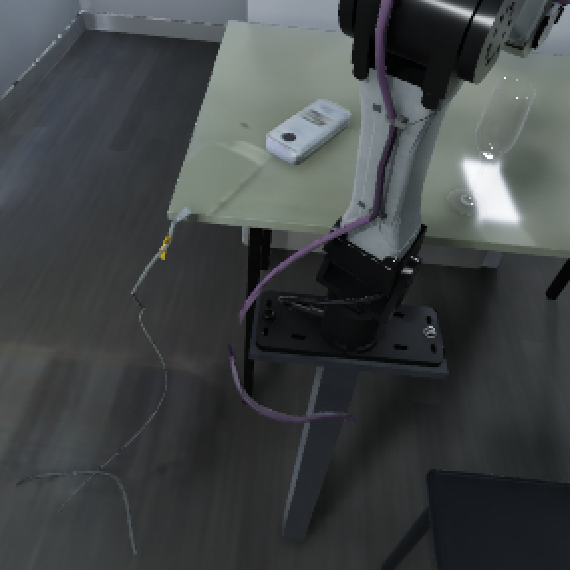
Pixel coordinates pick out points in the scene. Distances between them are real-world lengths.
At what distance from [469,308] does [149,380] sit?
0.905m

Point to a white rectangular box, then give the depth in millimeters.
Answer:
(300,145), 738 millimeters

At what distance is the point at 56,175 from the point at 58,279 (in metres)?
0.456

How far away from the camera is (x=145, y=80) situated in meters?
2.132

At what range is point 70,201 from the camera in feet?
5.512

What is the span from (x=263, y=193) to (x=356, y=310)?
265 millimetres

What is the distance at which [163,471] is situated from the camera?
1241 millimetres

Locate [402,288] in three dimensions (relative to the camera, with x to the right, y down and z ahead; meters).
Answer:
(0.109, -0.006, 0.492)

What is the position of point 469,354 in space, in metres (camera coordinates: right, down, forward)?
(0.496, 0.155, 1.462)

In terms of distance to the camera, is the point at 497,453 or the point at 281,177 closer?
the point at 281,177

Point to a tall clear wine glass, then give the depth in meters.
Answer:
(515, 102), 0.568 meters

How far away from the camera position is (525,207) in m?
0.736

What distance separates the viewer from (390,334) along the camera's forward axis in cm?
58.4

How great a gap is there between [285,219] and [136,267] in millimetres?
965

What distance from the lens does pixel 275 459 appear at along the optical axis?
4.173ft

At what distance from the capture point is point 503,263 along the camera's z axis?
5.445 ft

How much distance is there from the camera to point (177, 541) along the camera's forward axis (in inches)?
46.10
